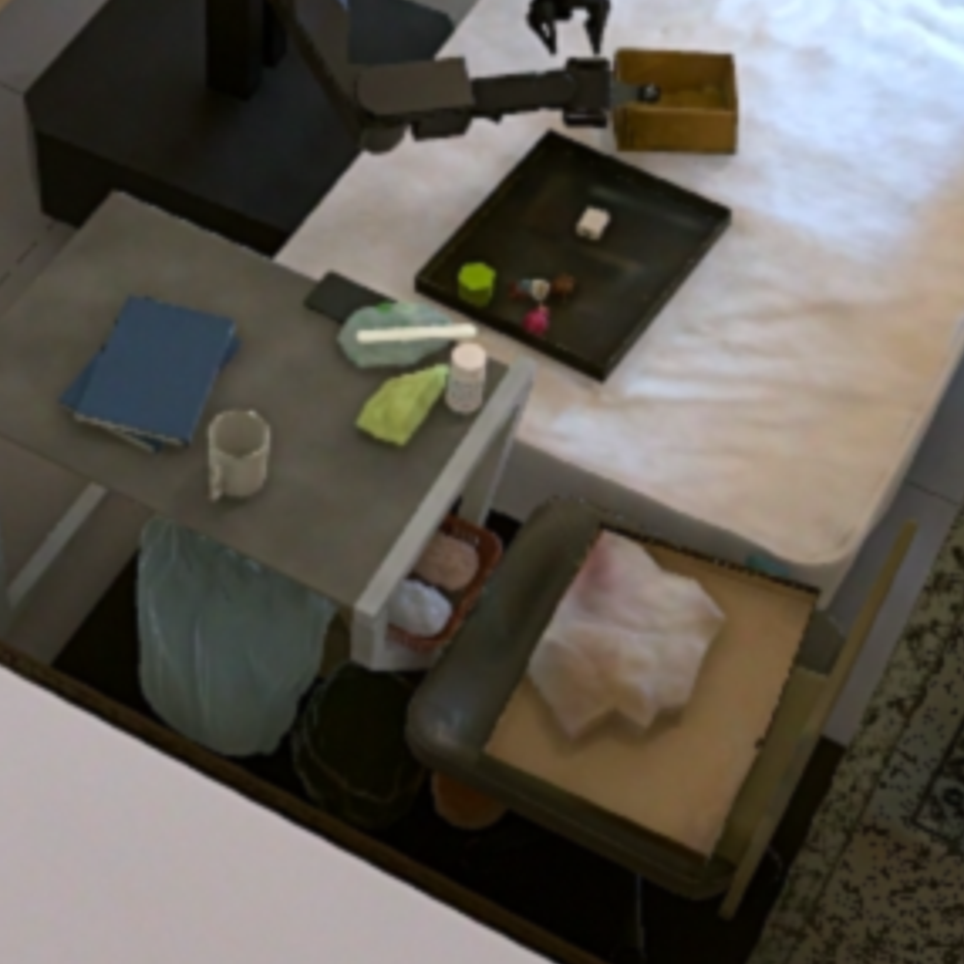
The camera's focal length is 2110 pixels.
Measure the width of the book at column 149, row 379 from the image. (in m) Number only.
0.15
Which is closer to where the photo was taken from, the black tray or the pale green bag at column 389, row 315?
pale green bag
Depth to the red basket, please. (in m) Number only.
2.76
